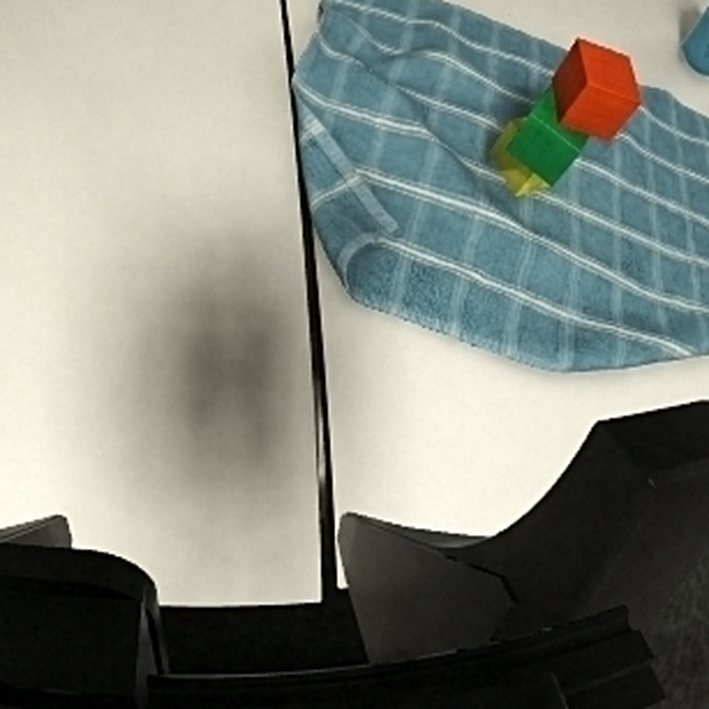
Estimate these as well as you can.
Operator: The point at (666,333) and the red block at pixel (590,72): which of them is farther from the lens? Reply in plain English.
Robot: Of the point at (666,333) and the red block at pixel (590,72), the camera is farther from the point at (666,333).
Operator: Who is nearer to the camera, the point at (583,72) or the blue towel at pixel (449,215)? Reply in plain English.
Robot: Out of the point at (583,72) and the blue towel at pixel (449,215), closest to the camera is the point at (583,72).
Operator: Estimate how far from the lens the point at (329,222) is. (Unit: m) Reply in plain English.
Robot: The camera sees the point at (329,222) at a depth of 0.442 m.
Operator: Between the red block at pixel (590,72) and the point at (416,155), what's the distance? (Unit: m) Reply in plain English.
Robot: The vector from the red block at pixel (590,72) to the point at (416,155) has a length of 0.171 m.
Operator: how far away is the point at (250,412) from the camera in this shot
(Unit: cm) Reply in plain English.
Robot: From the lens, the point at (250,412) is about 40.9 cm away.
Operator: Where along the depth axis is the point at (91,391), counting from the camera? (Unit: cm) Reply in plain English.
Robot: The point at (91,391) has a depth from the camera of 38.6 cm.
